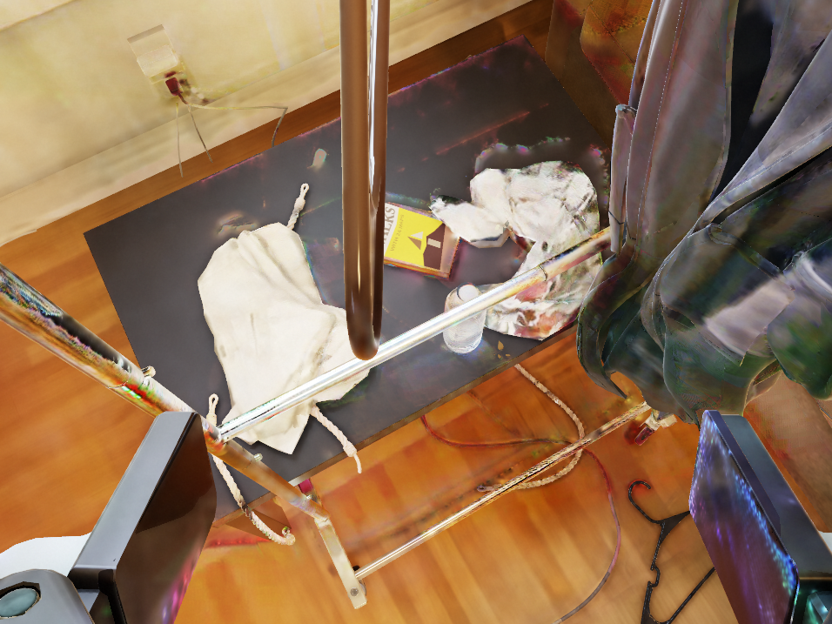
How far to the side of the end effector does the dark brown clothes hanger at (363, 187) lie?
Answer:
Left 20 mm
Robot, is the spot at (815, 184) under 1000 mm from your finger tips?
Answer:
Yep
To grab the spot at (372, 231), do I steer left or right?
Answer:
Left
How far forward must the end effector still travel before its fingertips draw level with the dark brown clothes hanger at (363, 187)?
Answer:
Roughly 44 mm
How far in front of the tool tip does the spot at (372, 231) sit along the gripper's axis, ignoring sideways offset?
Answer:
Roughly 71 mm
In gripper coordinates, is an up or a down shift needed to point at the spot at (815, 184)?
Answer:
Down
